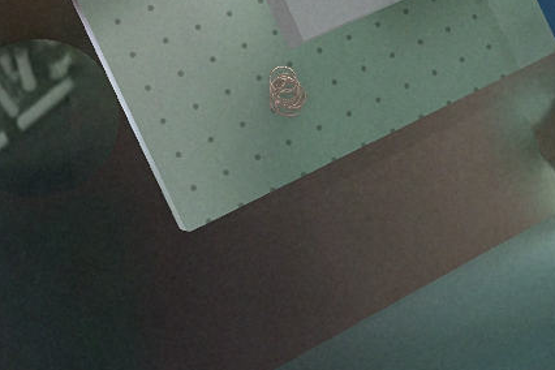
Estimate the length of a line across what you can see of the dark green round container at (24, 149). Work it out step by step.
True span ≈ 10.4 cm
Opposite edges: (37, 39), (37, 198)
Span in pixels = 198 - 39 = 159 px
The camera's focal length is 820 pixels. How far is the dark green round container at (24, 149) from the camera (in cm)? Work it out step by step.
Depth = focal length * true span / span in pixels = 820 * 10.4 / 159 = 53.6 cm
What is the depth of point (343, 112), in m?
0.577
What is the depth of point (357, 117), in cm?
57.9
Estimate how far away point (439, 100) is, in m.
0.594
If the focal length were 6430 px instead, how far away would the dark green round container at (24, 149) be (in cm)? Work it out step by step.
Depth = focal length * true span / span in pixels = 6430 * 10.4 / 159 = 420.6 cm
